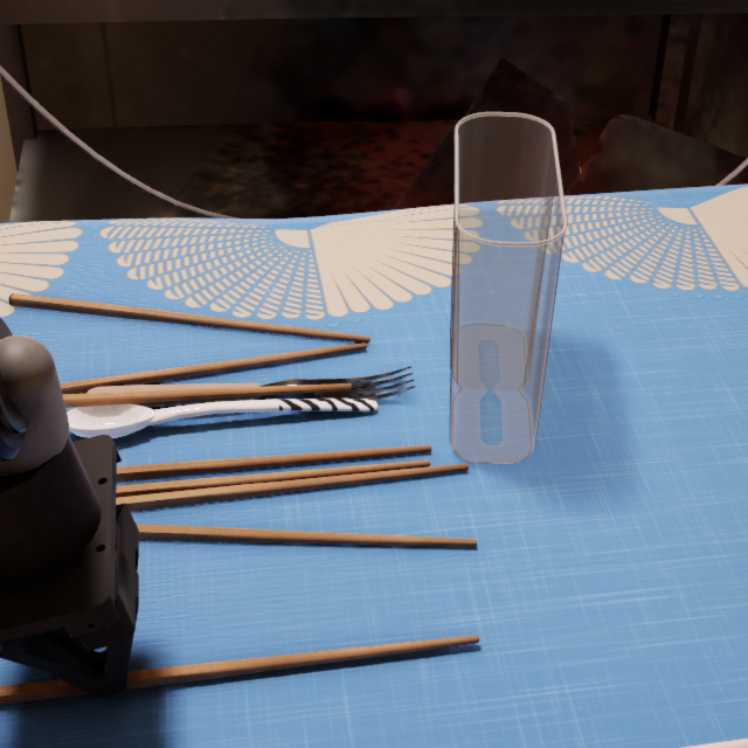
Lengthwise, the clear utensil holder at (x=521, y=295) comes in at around 20.4 centimetres.
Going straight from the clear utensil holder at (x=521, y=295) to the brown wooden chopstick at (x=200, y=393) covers 20.4 centimetres.
